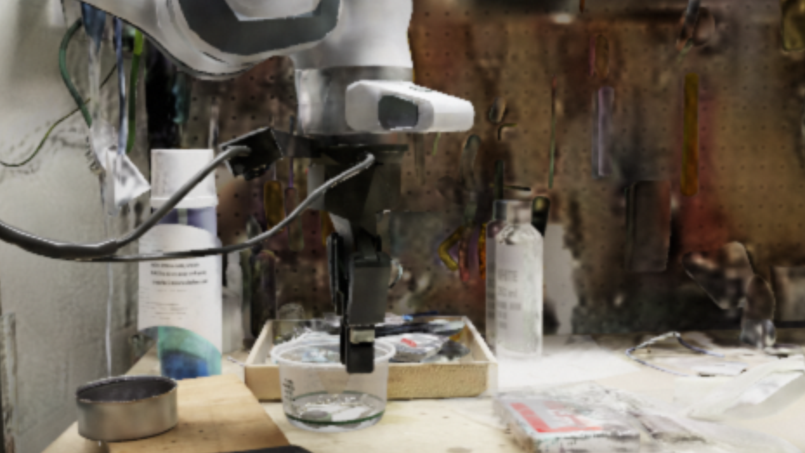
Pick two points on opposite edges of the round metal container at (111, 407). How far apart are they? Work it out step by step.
Physical size ≈ 8.2 cm
Opposite edges: (76, 408), (178, 408)
Apparent size = 178 − 76 = 102 px
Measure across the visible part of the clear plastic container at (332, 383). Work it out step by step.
Physical size ≈ 9.6 cm
Opposite edges: (281, 383), (386, 383)
Apparent size = 386 − 281 = 105 px
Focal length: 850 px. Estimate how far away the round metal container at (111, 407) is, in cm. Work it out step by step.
Depth = focal length × physical size ÷ apparent size = 850 × 8.2 ÷ 102 = 68.3 cm
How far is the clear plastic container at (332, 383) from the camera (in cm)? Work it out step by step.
Depth = focal length × physical size ÷ apparent size = 850 × 9.6 ÷ 105 = 77.7 cm
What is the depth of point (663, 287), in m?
1.13
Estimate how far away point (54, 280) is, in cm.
119.4
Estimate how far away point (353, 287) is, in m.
0.60
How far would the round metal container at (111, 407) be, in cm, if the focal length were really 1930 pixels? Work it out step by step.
Depth = focal length × physical size ÷ apparent size = 1930 × 8.2 ÷ 102 = 155.2 cm
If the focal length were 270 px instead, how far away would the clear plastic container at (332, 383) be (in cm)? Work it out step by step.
Depth = focal length × physical size ÷ apparent size = 270 × 9.6 ÷ 105 = 24.7 cm
